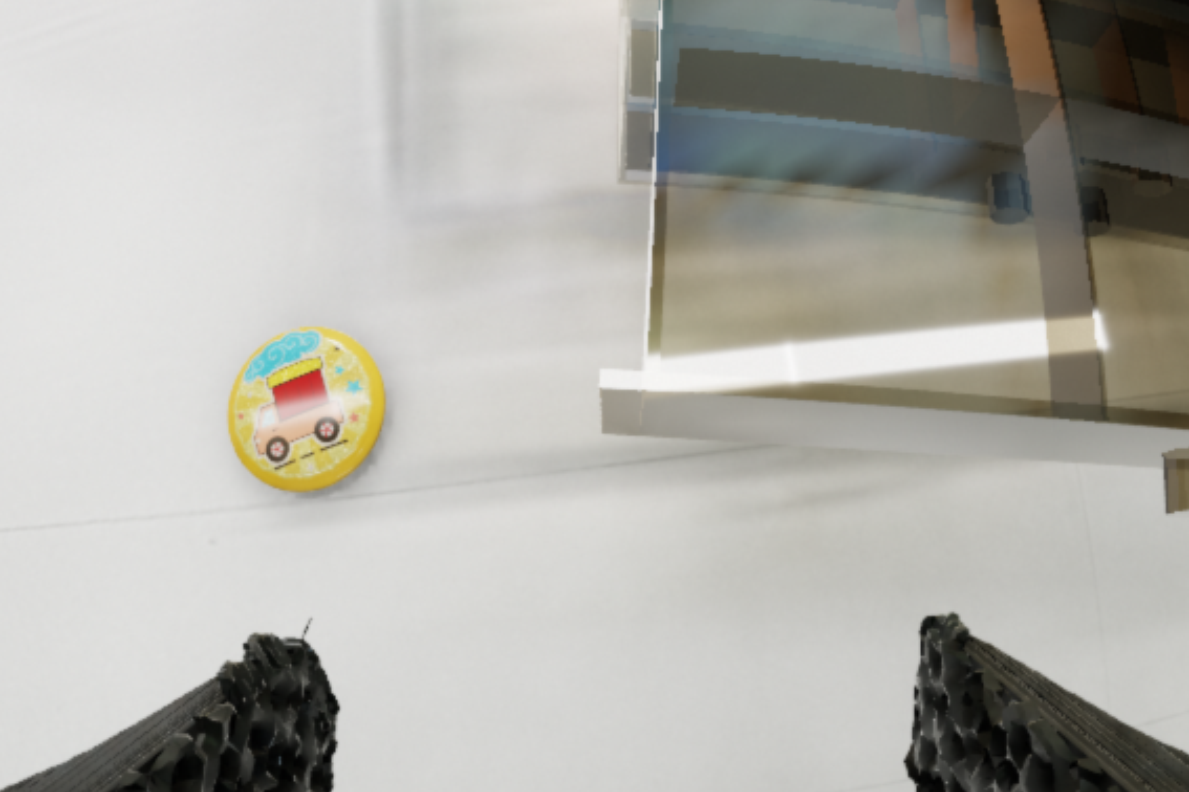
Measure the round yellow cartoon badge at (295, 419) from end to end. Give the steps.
Real size ~ 4.3 cm
Opposite edges: (246, 469), (365, 349)
Size in pixels = sqrt((365 - 246)**2 + (469 - 349)**2) = 169 px
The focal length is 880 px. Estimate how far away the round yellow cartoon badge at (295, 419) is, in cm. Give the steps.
Distance = focal length * real size / size in pixels = 880 * 4.3 / 169 = 22.4 cm
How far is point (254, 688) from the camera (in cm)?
7.9
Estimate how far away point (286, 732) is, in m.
0.084
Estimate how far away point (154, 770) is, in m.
0.061
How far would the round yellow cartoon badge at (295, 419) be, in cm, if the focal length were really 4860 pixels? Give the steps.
Distance = focal length * real size / size in pixels = 4860 * 4.3 / 169 = 123.7 cm
